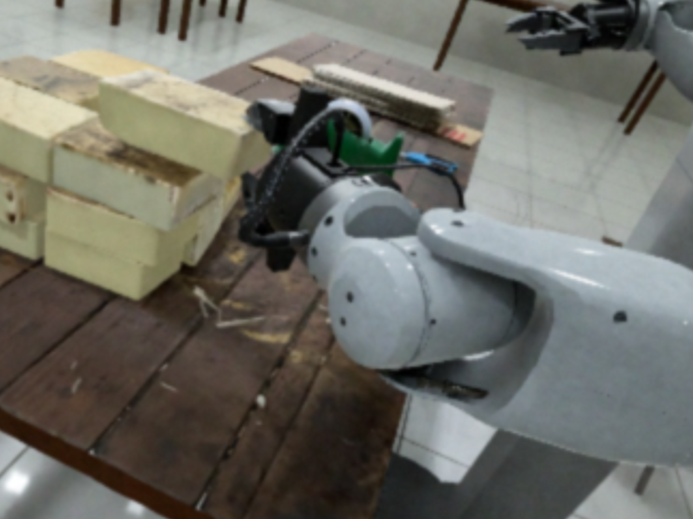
how far apart the cream foam block located at (183, 131) and the surface at (610, 312) About 13.9 inches.
I want to know how far the cream foam block located at (183, 131) is from the camera. About 19.8 inches.
Pick the nearer of the surface at (215, 380) and the surface at (408, 95). The surface at (215, 380).
